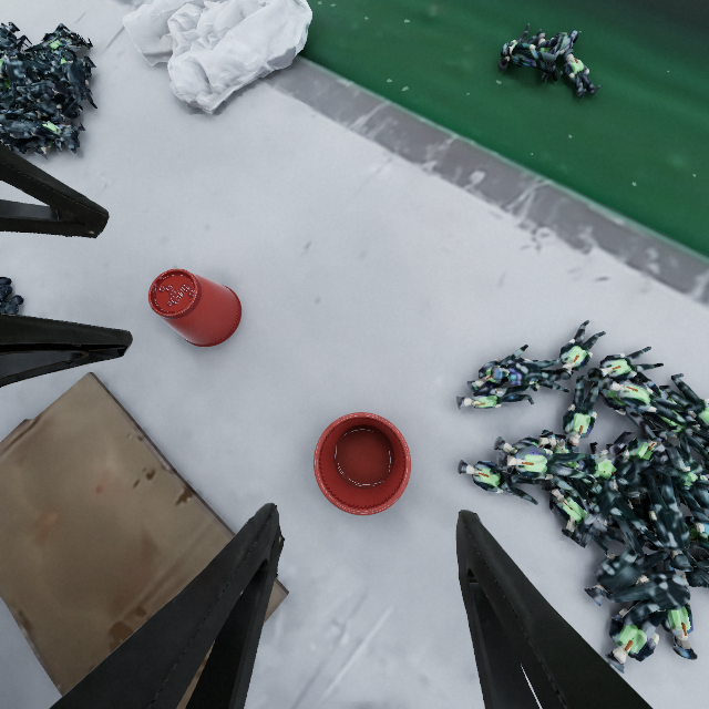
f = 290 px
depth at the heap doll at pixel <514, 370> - 129 millimetres
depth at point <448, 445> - 143 millimetres
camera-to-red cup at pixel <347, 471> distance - 132 millimetres
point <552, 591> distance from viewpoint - 127 millimetres
